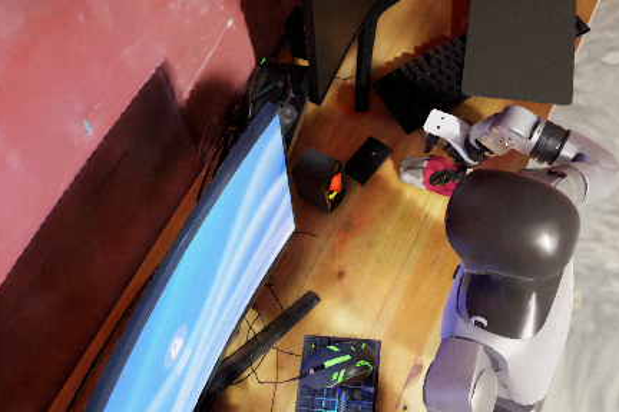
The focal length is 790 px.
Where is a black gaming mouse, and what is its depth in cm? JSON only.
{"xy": [336, 372], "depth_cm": 123.0}
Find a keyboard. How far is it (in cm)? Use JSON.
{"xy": [434, 72], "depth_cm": 155.4}
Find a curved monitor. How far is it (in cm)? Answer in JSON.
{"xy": [244, 223], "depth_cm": 108.4}
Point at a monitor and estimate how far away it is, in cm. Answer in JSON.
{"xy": [320, 22], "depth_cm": 128.1}
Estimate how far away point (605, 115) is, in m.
2.380
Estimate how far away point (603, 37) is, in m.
2.522
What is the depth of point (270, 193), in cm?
112.9
